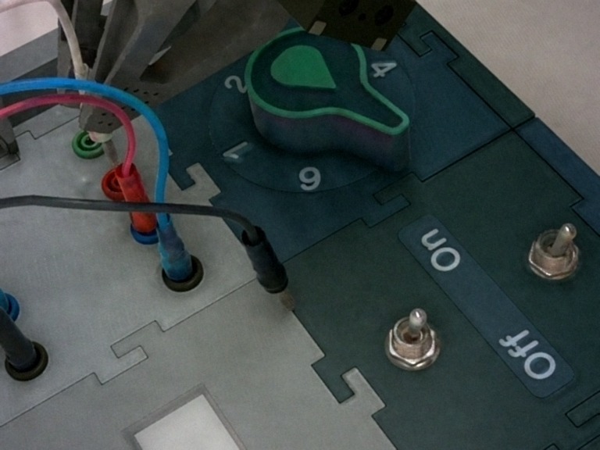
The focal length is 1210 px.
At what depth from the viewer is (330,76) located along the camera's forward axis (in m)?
0.412

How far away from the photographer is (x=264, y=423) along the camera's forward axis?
362 millimetres

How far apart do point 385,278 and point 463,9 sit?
0.228 m

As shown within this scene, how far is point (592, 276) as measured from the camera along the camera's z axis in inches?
14.93

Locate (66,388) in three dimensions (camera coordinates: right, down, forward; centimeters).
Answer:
(-7.2, 5.1, 37.7)

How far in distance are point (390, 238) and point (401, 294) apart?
0.87 inches

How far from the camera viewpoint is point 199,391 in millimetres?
372

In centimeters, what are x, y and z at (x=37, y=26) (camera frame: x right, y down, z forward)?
(-13.0, -9.9, 60.3)

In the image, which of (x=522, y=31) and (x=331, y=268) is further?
(x=522, y=31)

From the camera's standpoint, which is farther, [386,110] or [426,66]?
[426,66]

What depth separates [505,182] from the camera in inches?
15.92

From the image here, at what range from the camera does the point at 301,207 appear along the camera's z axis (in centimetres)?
40.8

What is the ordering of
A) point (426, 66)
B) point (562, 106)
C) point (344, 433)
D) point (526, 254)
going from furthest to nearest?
point (562, 106)
point (426, 66)
point (526, 254)
point (344, 433)

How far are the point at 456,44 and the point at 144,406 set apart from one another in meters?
0.175

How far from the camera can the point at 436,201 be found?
40.3 centimetres

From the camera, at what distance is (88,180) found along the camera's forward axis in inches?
16.74

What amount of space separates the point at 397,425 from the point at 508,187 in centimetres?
9.4
